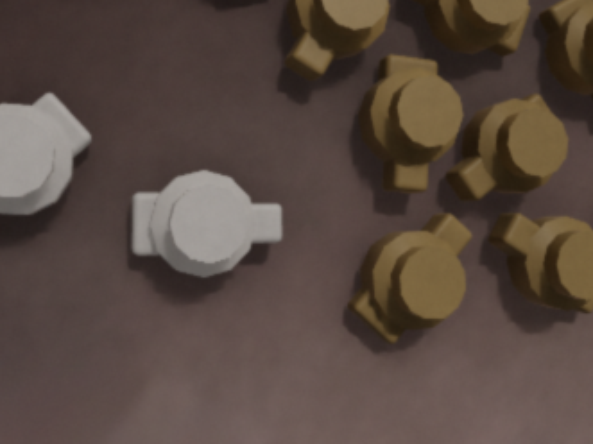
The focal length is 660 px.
What is the distance between the camera and the surface at 427,278?
=> 0.110m.
What's the camera depth reading for the surface at 228,208?
=> 0.100m.
In this photo, does the surface at 550,269 lie less than 0.3m from the point the shot was taken from?
=> Yes.
dist the surface at 550,269 to the surface at 228,208?
=> 0.058m.
If I drew a straight line from the surface at 427,278 to the surface at 140,194, how long would it be?
=> 0.048m.
the depth at the surface at 162,222?
=> 0.101m.
